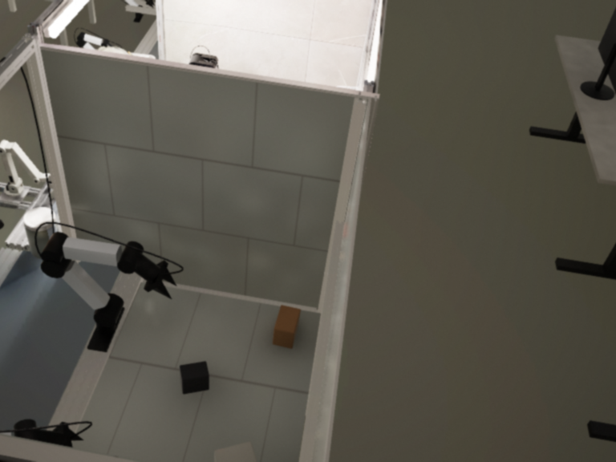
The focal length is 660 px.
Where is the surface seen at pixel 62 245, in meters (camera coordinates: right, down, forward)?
(-0.781, 0.047, 2.091)

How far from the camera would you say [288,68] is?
3.36 meters

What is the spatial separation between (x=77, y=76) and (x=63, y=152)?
1.068 ft

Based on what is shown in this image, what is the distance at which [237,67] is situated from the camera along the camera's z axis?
11.161ft

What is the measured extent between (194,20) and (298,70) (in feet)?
1.87

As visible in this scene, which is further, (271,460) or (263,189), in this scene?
(263,189)

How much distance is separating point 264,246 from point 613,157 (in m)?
2.16

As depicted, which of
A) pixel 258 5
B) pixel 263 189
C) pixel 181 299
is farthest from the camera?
pixel 258 5

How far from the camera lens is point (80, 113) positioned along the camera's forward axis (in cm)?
213.2

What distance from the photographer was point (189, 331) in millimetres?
2425

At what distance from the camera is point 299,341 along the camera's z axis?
244.6 centimetres

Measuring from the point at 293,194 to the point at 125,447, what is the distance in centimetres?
97.8

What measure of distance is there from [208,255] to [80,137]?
2.089 ft

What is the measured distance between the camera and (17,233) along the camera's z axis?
2.69 m

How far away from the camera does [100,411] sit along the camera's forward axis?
7.061 feet

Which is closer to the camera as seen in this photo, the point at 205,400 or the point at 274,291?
the point at 205,400

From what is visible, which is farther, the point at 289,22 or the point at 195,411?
the point at 289,22

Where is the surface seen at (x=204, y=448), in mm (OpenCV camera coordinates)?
(-330, 691, 2099)

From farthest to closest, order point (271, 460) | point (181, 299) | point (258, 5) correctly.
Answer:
point (258, 5) → point (181, 299) → point (271, 460)

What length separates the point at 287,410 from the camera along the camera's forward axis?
87.87 inches

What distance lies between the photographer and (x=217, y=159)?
218.6 centimetres

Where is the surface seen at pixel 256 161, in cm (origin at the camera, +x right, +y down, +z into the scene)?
(-17.0, -22.7, 217.2)

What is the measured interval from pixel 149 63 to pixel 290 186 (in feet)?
1.96
